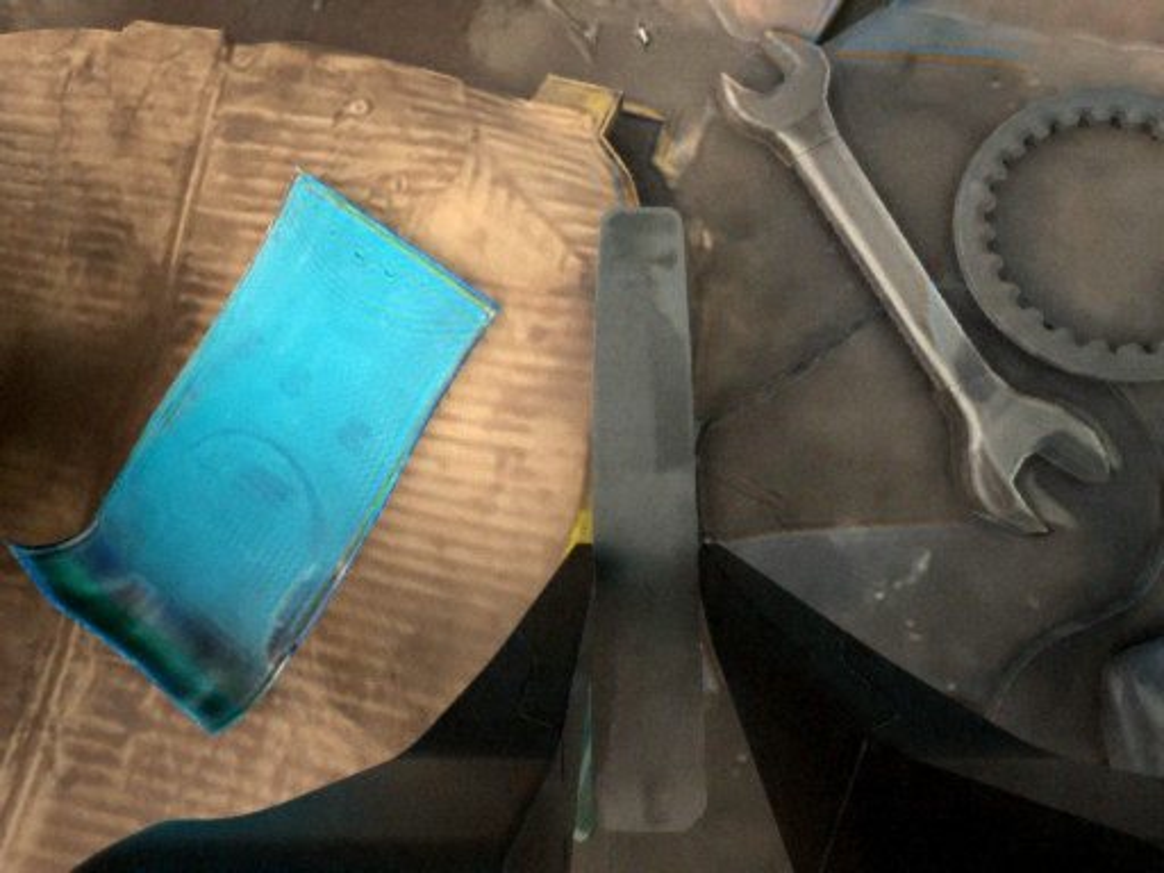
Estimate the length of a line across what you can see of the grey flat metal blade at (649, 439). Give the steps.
True size ~ 15.0 cm
Edge pixels: (649, 207), (649, 831)
Size in pixels = 831 - 207 = 624 px
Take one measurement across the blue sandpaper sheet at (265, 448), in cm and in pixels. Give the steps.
True size ~ 16.0 cm
Edge pixels: (112, 647), (420, 250)
Size in pixels = sqrt((420 - 112)**2 + (647 - 250)**2) = 502 px
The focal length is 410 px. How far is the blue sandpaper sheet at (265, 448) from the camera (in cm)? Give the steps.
Distance = focal length * true size / size in pixels = 410 * 16.0 / 502 = 13.1 cm
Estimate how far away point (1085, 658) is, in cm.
15.0
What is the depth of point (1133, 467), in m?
0.157
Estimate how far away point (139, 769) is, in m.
0.142
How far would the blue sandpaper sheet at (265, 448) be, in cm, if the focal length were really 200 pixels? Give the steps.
Distance = focal length * true size / size in pixels = 200 * 16.0 / 502 = 6.4 cm
